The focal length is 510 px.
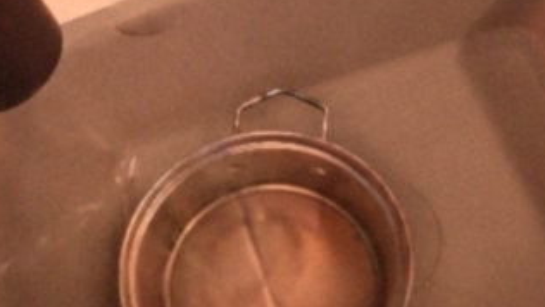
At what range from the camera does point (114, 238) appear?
8.26 inches

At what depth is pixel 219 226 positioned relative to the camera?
21.3 centimetres

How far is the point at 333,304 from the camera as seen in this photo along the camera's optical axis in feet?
0.627

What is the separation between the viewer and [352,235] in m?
0.204

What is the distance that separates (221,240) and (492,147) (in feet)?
0.360

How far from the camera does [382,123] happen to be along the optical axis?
229 mm

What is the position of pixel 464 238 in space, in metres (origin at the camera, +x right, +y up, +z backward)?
(0.068, -0.033, -0.200)

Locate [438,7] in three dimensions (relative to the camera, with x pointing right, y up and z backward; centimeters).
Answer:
(6.0, 5.3, -22.1)

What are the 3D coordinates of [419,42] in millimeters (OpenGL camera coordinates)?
(57, 43, -234)

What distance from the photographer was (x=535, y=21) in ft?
0.761

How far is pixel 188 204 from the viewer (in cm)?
20.9

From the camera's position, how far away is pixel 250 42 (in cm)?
20.8

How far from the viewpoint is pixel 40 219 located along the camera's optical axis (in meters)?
0.174
